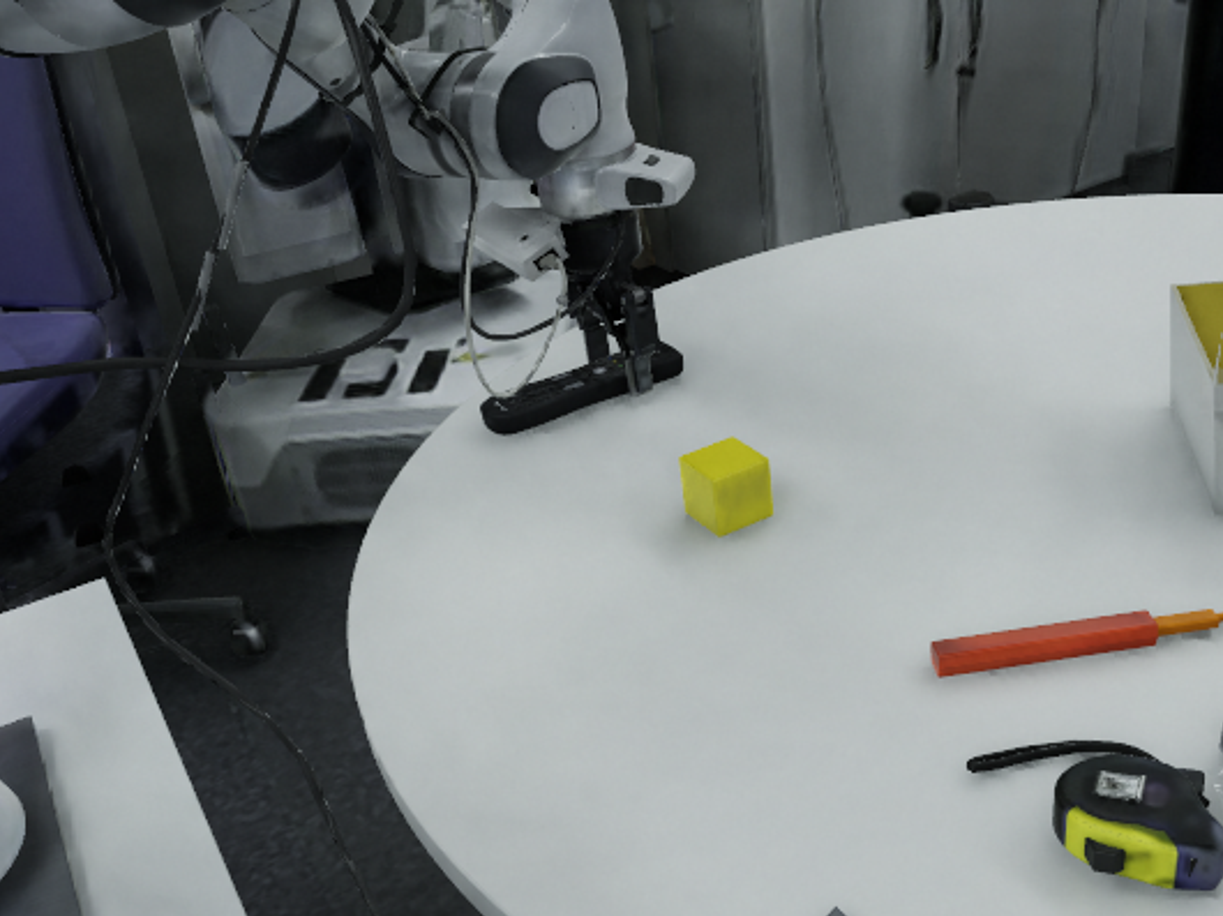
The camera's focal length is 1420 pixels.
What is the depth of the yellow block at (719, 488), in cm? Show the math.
Actual span: about 7.4 cm
Edges: (683, 503), (770, 469)
Span in the image = sqrt((770 - 683)^2 + (503 - 469)^2) = 93 px
Distance from the camera = focal length * actual span / span in the image = 1420 * 7.4 / 93 = 113.0 cm
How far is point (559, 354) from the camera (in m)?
1.38
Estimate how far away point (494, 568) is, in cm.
105.8
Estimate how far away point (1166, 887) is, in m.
0.70
